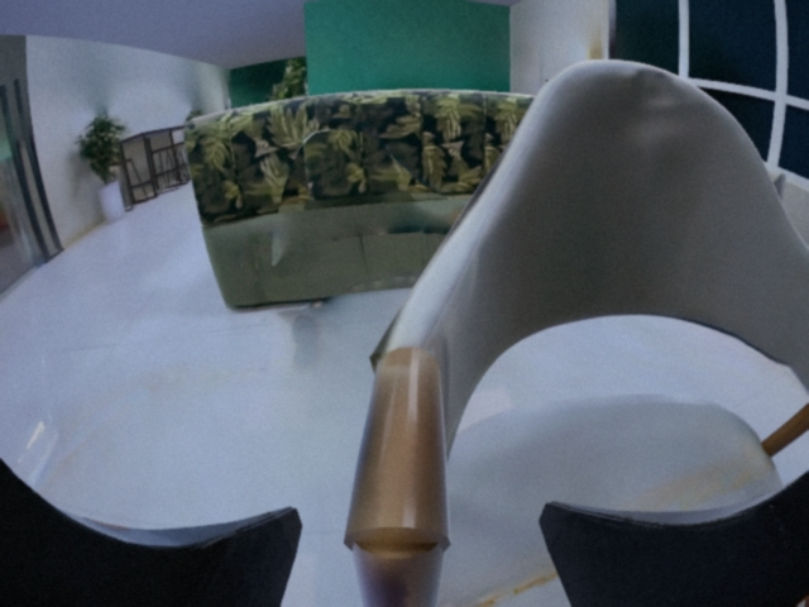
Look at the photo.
Looking at the image, how far left or right of the fingertips is the point at 689,314 (cm)? Round it.
Answer:
34cm to the right
To aim at the point at 685,199, where should the TCP go, across and up or down (cm)? Round it.
Answer:
29cm to the right, then 12cm up
The distance from the gripper fingertips to the point at 798,266 is what (cm)? Round it.
Answer:
43cm
Find the depth of the point at 689,314. Report lengths in cm. Round it.
Answer:
32cm
how far do the fingers have to go forward to get to the point at 685,199
Report lengths in cm. Round it.
Answer:
22cm
